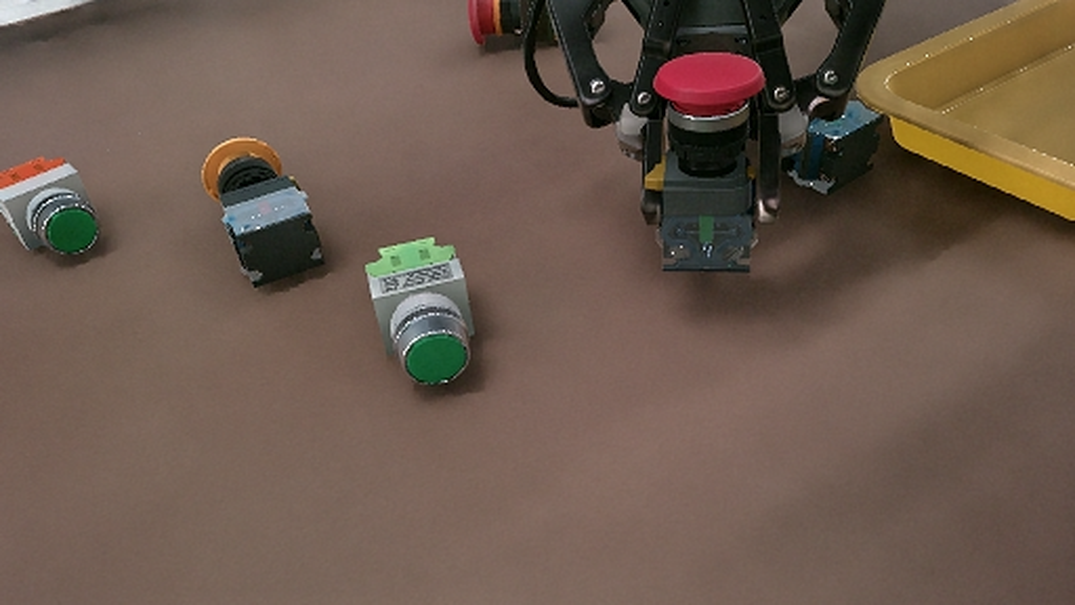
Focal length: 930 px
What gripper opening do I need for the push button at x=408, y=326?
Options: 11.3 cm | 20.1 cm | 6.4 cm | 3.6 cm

3.6 cm

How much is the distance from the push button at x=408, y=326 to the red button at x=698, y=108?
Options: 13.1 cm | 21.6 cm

13.1 cm

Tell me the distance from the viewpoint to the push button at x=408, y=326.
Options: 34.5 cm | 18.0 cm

34.5 cm

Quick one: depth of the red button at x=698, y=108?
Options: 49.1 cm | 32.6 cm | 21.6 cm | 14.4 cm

32.6 cm

